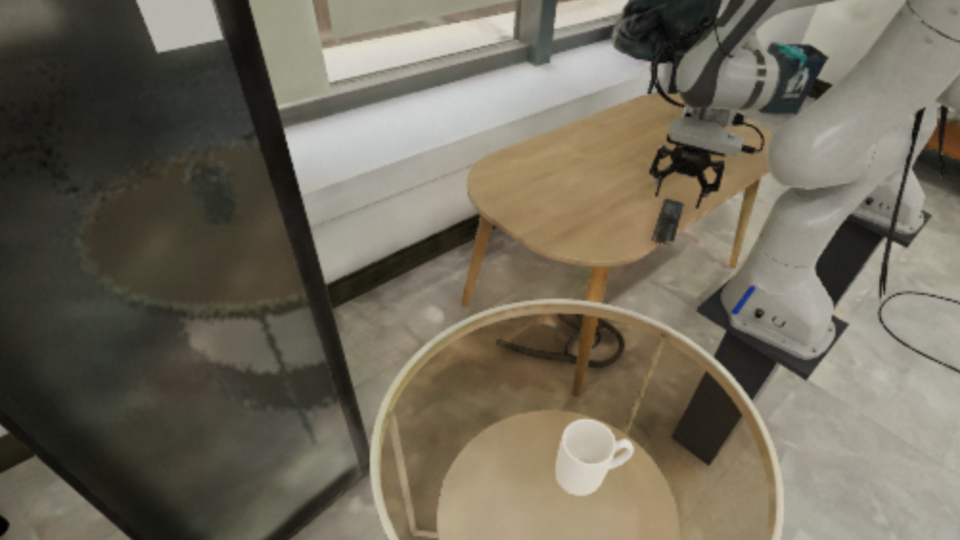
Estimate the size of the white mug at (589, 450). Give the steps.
Physical span ≈ 10.1 cm
Opposite edges: (557, 482), (609, 431)
Span in pixels = √((609 − 557)² + (482 − 431)²) = 73 px
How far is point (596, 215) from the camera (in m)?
1.214
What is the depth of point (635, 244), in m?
1.158
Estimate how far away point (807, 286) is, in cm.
95.6
